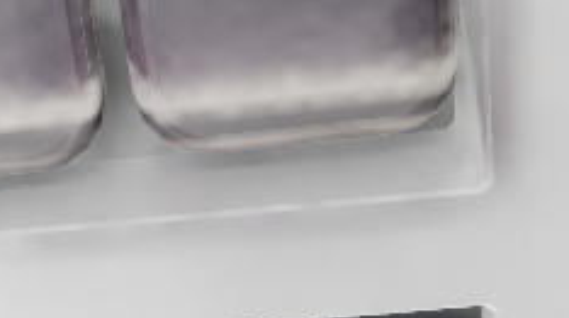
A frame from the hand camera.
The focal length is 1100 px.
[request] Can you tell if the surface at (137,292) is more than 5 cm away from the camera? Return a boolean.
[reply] True
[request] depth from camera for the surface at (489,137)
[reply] About 12.6 cm.
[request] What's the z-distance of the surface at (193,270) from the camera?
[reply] About 13.1 cm.
